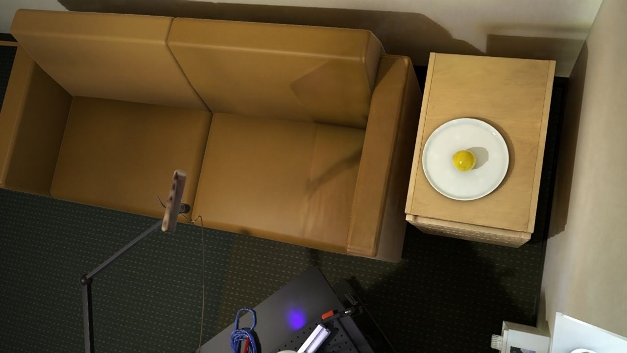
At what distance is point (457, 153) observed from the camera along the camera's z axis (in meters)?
1.76

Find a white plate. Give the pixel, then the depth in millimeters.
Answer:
(490, 162), 1778 millimeters

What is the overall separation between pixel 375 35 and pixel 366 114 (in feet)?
1.32

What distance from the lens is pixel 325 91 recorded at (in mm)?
2036

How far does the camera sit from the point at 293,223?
2.24m

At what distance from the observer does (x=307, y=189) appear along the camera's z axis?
7.343 ft

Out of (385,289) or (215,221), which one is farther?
(385,289)

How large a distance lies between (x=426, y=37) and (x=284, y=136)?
2.254 feet

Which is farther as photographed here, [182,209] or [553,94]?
[553,94]

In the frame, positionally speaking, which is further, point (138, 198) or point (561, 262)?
point (138, 198)

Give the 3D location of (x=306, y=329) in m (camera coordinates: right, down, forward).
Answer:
(-0.022, 0.501, 1.847)

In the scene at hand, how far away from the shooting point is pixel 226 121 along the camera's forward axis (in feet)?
7.88

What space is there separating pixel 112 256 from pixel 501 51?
1.62 metres

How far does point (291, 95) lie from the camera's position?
2.12 m

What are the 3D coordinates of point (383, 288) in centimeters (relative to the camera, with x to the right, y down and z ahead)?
(31.7, 50.2, 254.5)

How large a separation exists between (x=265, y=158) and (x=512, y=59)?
1016 millimetres

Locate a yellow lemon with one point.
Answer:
(462, 162)

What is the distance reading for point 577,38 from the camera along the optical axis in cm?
200.1

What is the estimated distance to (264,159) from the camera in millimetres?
2311
